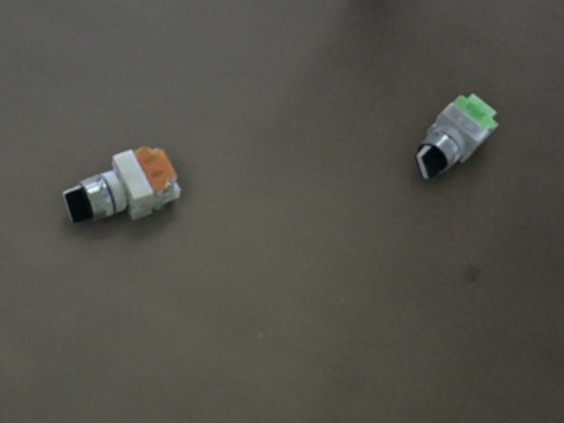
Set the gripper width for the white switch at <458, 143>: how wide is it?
Approximately 3.7 cm.

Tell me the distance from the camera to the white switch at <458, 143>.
Looks like 57.7 cm.

